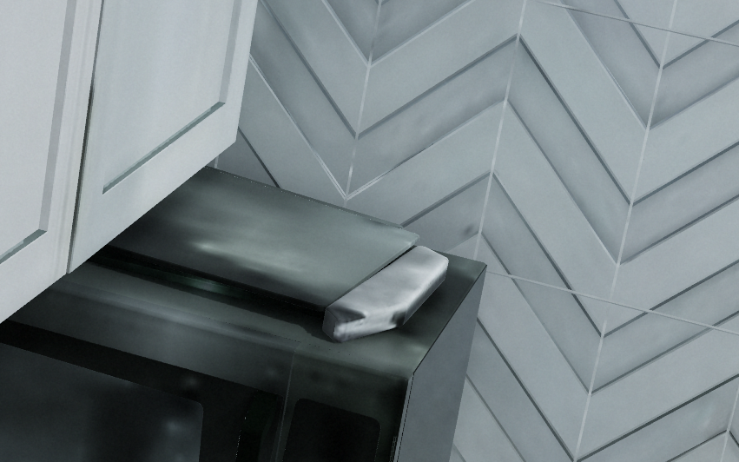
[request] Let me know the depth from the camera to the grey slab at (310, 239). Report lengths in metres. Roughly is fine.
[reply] 2.2 metres
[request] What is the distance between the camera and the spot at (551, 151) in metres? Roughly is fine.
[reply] 2.3 metres
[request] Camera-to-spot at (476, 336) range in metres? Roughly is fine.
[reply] 2.4 metres
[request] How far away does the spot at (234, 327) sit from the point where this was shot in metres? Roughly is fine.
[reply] 2.0 metres
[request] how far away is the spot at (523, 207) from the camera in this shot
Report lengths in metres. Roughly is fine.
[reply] 2.4 metres
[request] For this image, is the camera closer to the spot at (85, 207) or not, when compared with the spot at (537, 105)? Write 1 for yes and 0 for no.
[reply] 1
